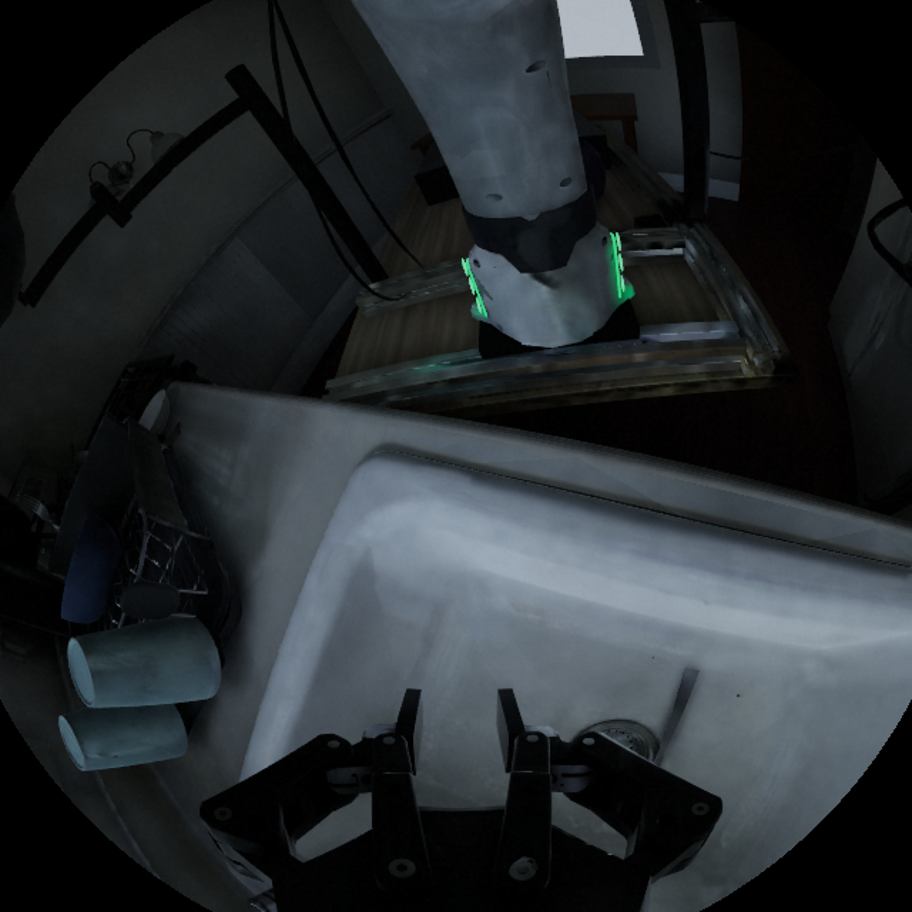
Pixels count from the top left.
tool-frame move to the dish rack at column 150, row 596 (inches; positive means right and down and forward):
(-9.4, -0.4, 2.1)
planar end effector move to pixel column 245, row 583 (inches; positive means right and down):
(-8.6, -0.1)
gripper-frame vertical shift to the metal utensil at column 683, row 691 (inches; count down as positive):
4.9
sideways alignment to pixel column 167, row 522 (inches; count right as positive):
-11.0
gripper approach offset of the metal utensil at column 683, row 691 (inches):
6.0
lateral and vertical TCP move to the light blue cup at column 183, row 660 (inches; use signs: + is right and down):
(-8.9, 1.8)
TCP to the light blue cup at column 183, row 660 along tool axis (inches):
2.7
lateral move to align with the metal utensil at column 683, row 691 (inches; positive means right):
9.7
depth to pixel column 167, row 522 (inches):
10.2
